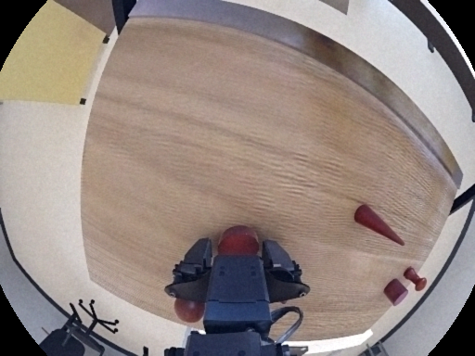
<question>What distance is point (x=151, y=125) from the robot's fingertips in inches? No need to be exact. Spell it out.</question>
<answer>six inches</answer>
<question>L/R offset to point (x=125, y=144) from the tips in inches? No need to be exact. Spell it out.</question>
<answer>left: five inches</answer>
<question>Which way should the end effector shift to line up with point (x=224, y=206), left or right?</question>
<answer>left</answer>
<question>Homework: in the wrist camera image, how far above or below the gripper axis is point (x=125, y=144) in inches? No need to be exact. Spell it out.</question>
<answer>up: four inches</answer>
